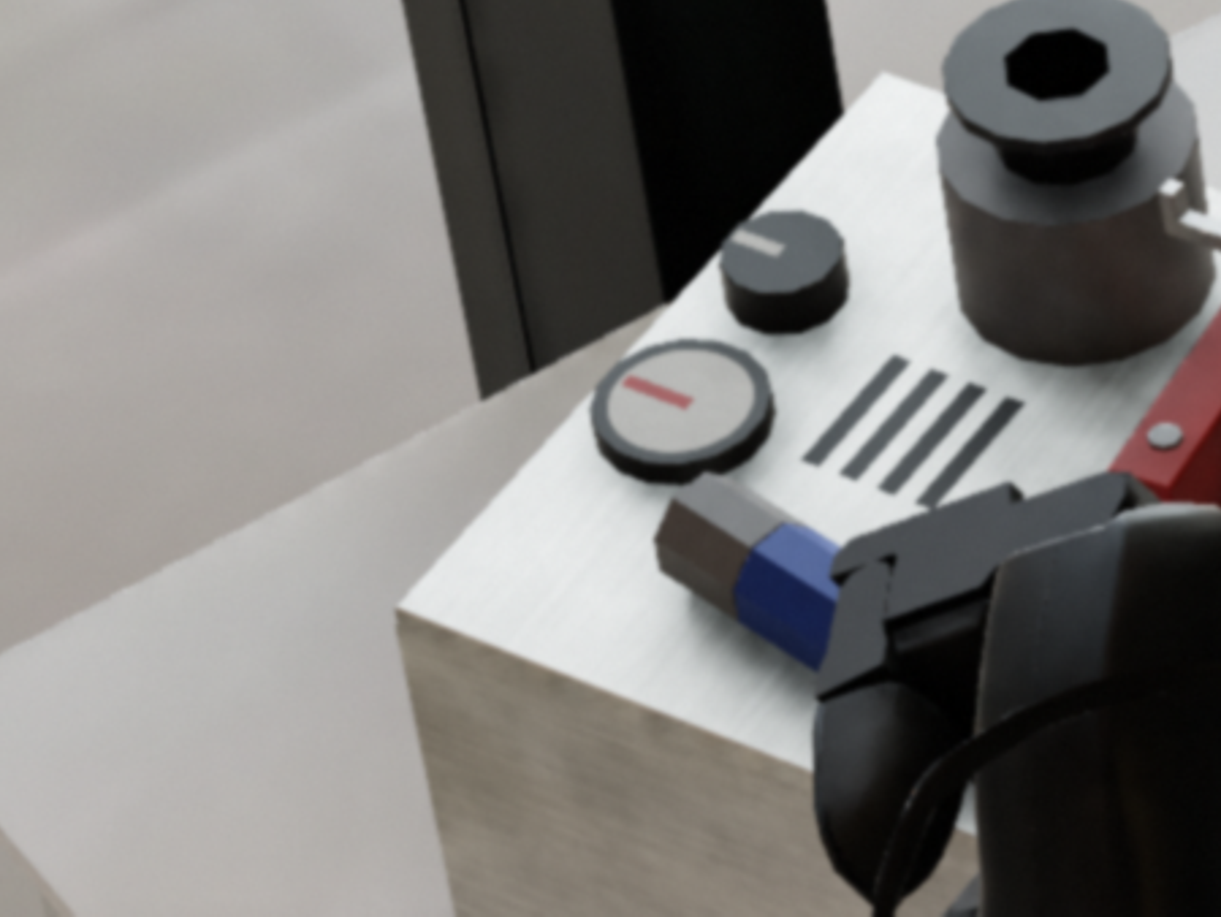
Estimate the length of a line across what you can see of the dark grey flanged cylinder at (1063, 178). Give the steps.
Real size ≈ 4.6 cm
Endpoints: (941, 194), (1201, 161)
Size in the image = sqrt((1201 - 941)^2 + (194 - 161)^2) = 262 px
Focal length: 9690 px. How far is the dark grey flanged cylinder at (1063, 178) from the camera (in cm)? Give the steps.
Depth = focal length * real size / size in the image = 9690 * 4.6 / 262 = 170.1 cm
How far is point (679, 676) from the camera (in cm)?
166.0
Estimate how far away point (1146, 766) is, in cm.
142.6
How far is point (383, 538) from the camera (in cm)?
186.3
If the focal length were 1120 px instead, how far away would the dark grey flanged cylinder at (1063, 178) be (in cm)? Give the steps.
Depth = focal length * real size / size in the image = 1120 * 4.6 / 262 = 19.7 cm
